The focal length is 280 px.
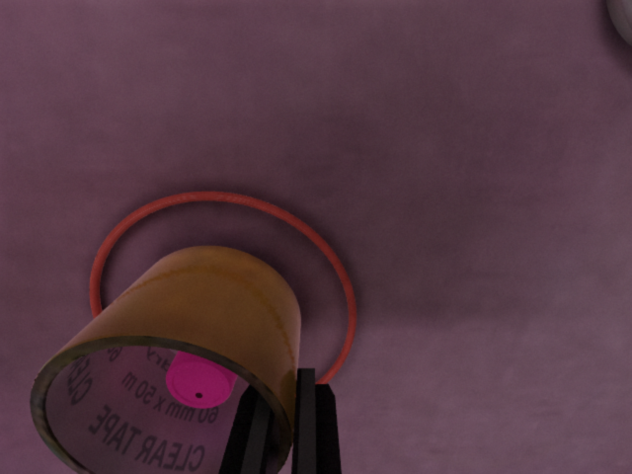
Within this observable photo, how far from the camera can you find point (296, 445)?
80mm

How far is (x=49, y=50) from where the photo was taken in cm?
11.4

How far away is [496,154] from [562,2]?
0.057 m

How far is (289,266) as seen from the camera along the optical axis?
148 millimetres

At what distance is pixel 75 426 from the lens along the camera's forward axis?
10.2 centimetres

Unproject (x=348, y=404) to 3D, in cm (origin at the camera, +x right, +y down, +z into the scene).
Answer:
(2.1, 10.9, 18.4)

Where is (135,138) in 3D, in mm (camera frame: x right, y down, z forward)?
(-80, -44, 126)

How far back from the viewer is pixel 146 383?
13.6 centimetres

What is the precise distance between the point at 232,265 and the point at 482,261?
124 mm

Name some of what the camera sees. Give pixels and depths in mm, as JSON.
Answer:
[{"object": "orange ring", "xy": [111, 236], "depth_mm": 137}]

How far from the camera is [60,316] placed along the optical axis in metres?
0.161

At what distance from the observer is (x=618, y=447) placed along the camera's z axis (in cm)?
19.7

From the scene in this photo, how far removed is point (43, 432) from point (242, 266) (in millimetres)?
83

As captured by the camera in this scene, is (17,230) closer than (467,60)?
No

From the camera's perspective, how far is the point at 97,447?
10.7 centimetres

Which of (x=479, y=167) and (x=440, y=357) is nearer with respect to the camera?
(x=479, y=167)

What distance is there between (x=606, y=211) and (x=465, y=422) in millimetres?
152
